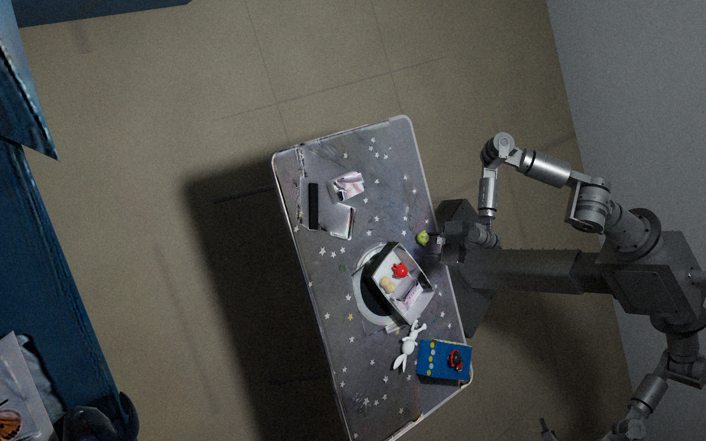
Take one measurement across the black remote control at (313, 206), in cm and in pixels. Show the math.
Physical size ~ 16.7 cm
Opposite edges: (313, 183), (313, 229)
Apparent size = 229 - 183 = 46 px
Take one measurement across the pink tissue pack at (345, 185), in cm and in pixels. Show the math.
Physical size ~ 13.7 cm
Opposite edges: (329, 193), (362, 178)
Apparent size = sqrt((362 - 329)**2 + (193 - 178)**2) = 36 px
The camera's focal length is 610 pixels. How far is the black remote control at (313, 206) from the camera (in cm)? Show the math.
Distance from the camera = focal length * physical size / apparent size = 610 * 16.7 / 46 = 221.5 cm
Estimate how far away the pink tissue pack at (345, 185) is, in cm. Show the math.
Distance from the camera = focal length * physical size / apparent size = 610 * 13.7 / 36 = 232.1 cm
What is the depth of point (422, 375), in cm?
251.9
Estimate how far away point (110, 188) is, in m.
2.476
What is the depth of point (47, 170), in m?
2.332
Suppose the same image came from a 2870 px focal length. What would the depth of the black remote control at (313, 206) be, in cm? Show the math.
Distance from the camera = focal length * physical size / apparent size = 2870 * 16.7 / 46 = 1041.9 cm
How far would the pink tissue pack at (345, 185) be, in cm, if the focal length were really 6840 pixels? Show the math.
Distance from the camera = focal length * physical size / apparent size = 6840 * 13.7 / 36 = 2603.0 cm
